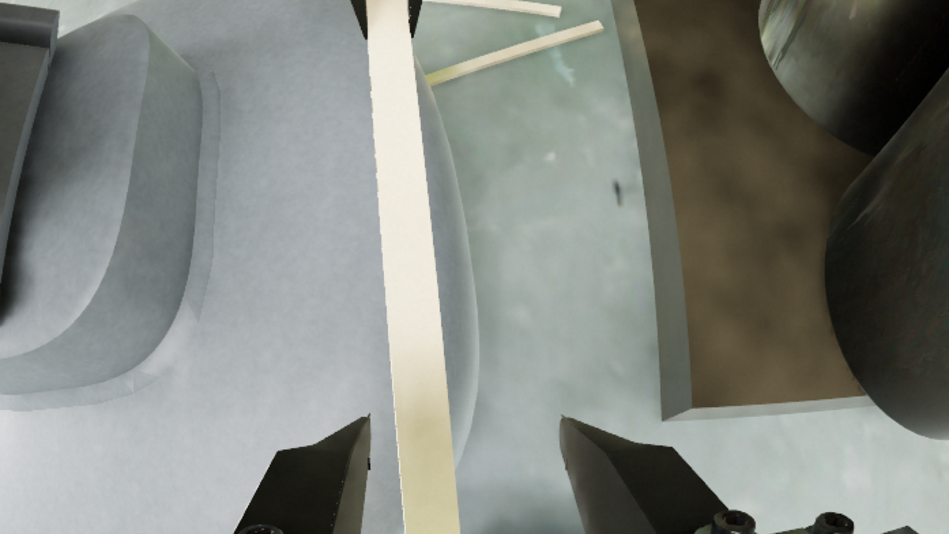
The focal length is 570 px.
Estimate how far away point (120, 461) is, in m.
0.29
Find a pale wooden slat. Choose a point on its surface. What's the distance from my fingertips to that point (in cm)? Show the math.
Where the fingertips would meet: pixel (464, 427), depth ≈ 12.3 cm
Pale wooden slat: pixel (428, 444), depth ≈ 14.9 cm
Ahead = object depth − fingertip depth = 14.9 − 12.3 = 2.6 cm
Right of the fingertips ≈ -0.8 cm
Down from the fingertips ≈ 1.2 cm
Straight-line distance = √(ahead² + right² + down²) = √(2.6² + (-0.8)² + 1.2²) = 3.0 cm
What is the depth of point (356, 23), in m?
0.38
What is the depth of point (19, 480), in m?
0.30
